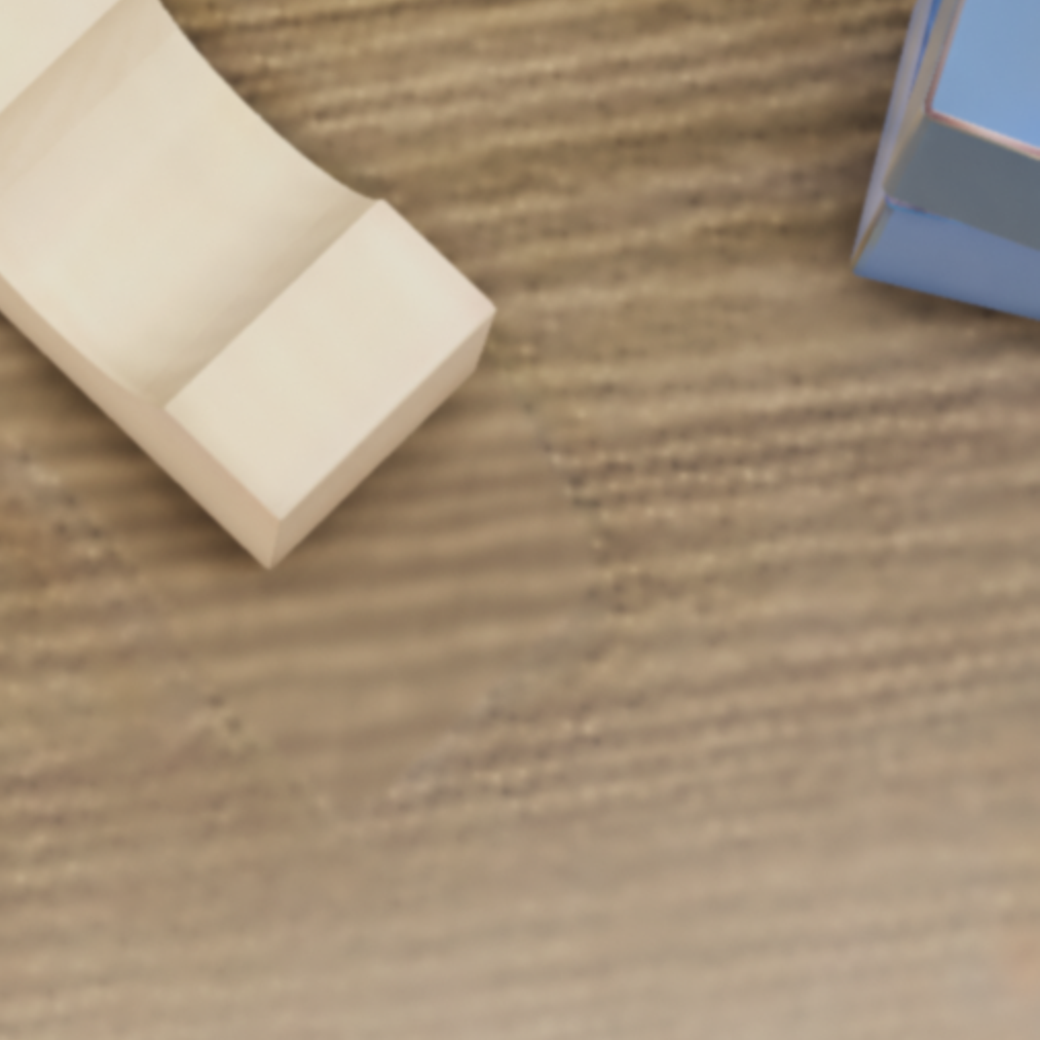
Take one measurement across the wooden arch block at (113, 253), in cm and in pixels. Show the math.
Actual span ≈ 3.1 cm
Opposite edges: (31, 339), (252, 111)
Apparent span = √((252 − 31)² + (339 − 111)²) = 318 px
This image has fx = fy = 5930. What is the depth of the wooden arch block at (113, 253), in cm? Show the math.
Depth = focal length × actual span ÷ apparent span = 5930 × 3.1 ÷ 318 = 57.8 cm
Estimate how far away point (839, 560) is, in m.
0.575
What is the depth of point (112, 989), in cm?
56.4
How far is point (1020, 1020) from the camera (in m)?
0.565
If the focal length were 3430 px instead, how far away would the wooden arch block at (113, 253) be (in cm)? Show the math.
Depth = focal length × actual span ÷ apparent span = 3430 × 3.1 ÷ 318 = 33.4 cm
